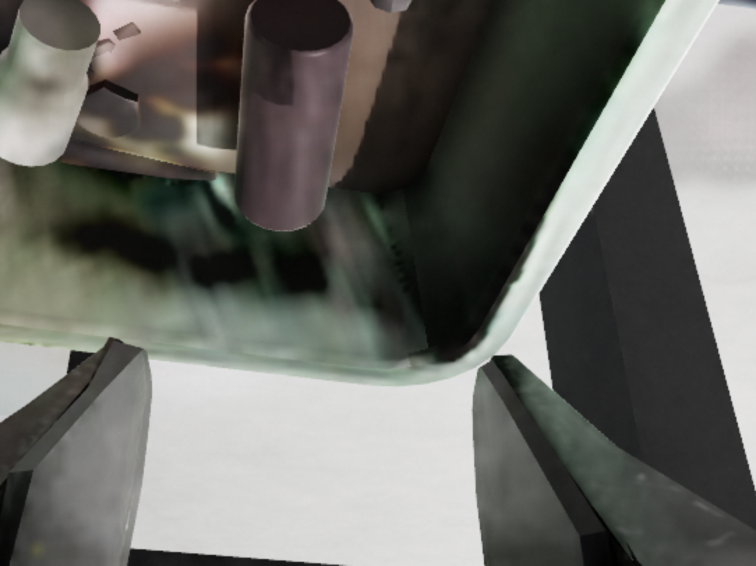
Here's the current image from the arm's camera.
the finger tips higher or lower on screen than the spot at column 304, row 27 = lower
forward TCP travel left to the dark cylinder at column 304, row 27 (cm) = 6
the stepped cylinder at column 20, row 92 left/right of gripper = left
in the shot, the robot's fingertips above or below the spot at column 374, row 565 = above
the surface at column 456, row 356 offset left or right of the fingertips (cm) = right: 3
